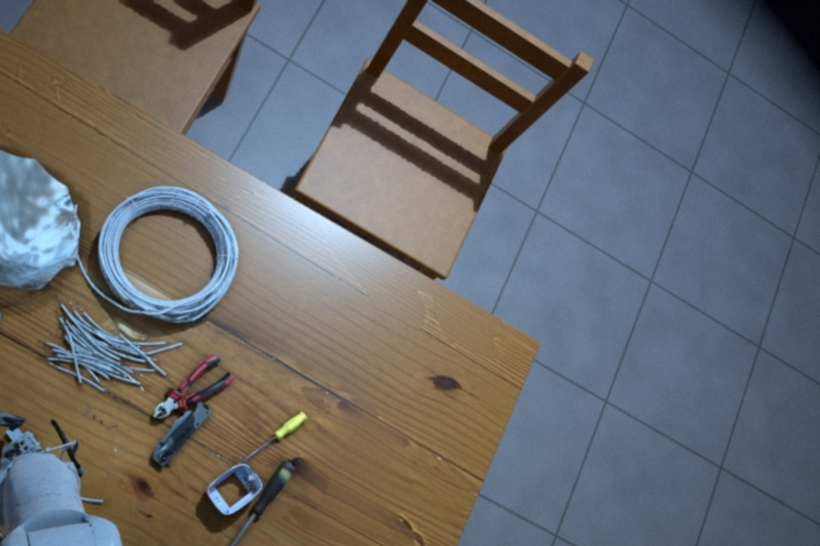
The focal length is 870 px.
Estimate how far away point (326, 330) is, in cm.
167.1
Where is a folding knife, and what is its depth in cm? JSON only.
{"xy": [195, 417], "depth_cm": 155.2}
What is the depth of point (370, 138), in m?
2.11
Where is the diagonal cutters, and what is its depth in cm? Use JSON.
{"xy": [182, 388], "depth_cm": 154.7}
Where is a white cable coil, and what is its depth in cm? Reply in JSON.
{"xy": [226, 233], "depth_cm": 161.5}
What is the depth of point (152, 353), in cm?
155.8
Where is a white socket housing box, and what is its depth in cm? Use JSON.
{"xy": [244, 472], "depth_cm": 156.4}
